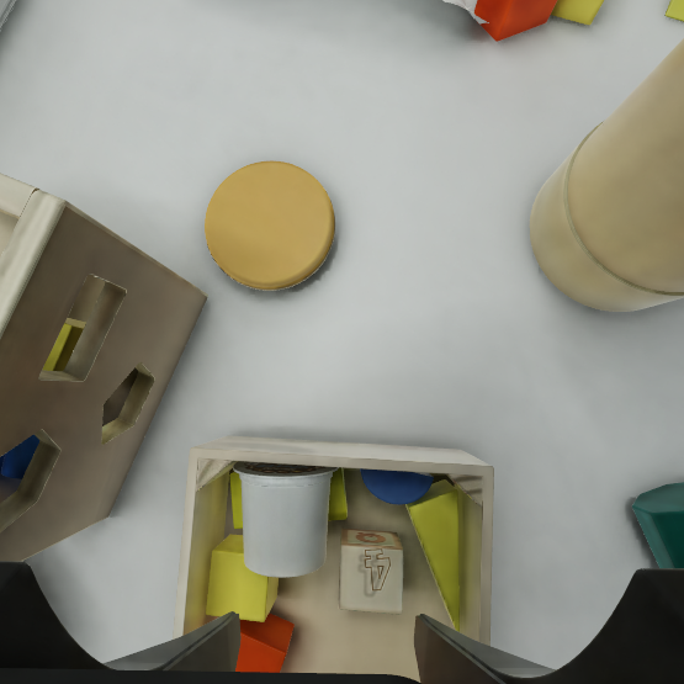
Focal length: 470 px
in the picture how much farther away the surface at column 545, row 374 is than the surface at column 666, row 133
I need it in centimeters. About 11.0 cm
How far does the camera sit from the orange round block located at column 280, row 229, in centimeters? About 26.1 cm
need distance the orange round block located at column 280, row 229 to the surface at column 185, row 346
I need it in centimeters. About 8.8 cm
